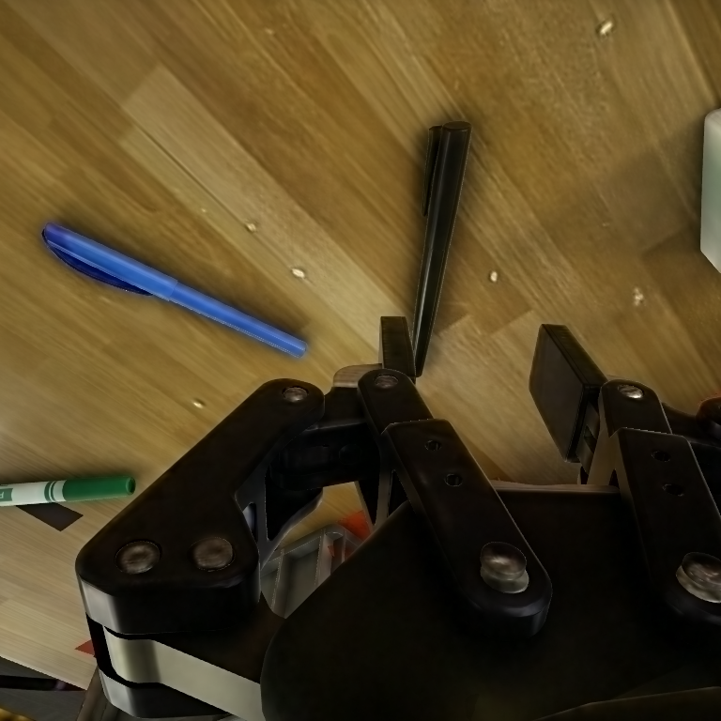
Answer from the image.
Question: How long would a straight line from the black pen at pixel (428, 309) to the spot at (697, 328) be? Round it.
Answer: about 14 cm

Question: Can you measure the spot at (445, 436) to the blue pen at pixel (183, 295)? Round it.
Answer: about 22 cm

Question: How much greater is the camera distance to the spot at (62, 539) than to the black pen at pixel (428, 309)? Round it.
Answer: about 16 cm

